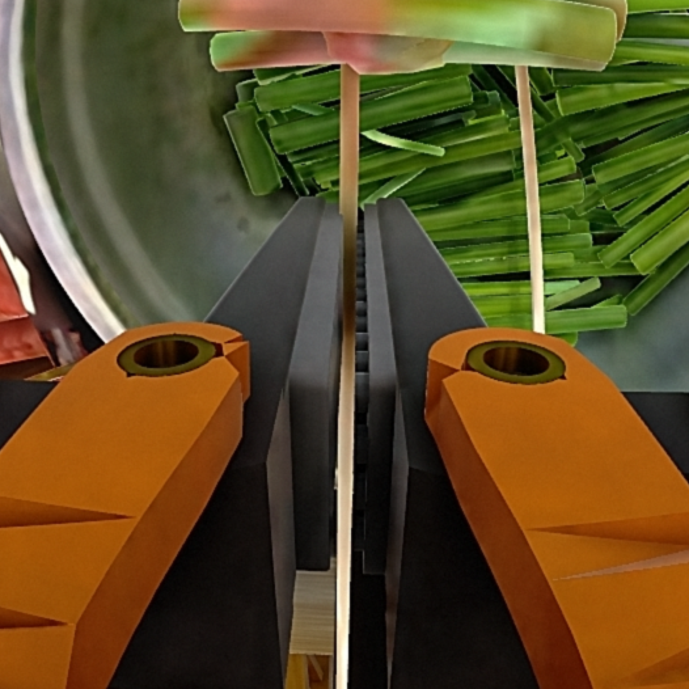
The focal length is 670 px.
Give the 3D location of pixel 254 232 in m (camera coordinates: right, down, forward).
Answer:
(-0.025, -0.031, 0.183)

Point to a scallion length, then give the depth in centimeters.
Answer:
(599, 321), 18.3 centimeters

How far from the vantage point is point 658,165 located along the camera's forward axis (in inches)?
6.75

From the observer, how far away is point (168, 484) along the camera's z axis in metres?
0.027

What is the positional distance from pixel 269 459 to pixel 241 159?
0.477ft

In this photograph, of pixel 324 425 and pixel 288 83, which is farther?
pixel 288 83

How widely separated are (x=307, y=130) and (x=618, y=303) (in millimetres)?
105

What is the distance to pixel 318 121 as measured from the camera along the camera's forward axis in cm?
15.6

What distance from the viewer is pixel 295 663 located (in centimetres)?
124.9

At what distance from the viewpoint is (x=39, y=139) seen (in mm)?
125

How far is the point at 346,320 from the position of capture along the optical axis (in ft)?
0.342

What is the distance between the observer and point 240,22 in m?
0.077

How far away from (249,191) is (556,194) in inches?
3.31

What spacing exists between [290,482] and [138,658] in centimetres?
1.8

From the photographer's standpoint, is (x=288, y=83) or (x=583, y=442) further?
(x=288, y=83)

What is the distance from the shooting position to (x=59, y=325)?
0.168 meters

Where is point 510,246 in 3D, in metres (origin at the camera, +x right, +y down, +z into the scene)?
(0.046, -0.027, 0.181)
